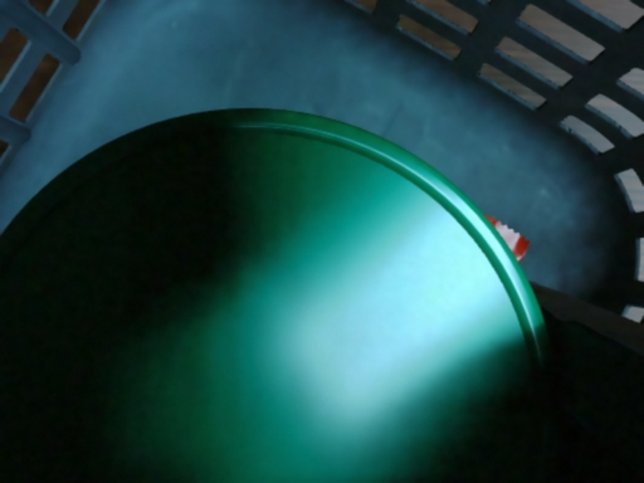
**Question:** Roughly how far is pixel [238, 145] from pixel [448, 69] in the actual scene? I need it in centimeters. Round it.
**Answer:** 20

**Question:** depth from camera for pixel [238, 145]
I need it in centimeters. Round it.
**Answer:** 7

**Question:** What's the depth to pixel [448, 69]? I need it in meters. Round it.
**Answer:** 0.25

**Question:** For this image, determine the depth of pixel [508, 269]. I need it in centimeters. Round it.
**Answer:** 7

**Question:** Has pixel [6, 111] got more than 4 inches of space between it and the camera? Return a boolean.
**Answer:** true

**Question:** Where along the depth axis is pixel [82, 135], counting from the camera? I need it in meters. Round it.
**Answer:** 0.27

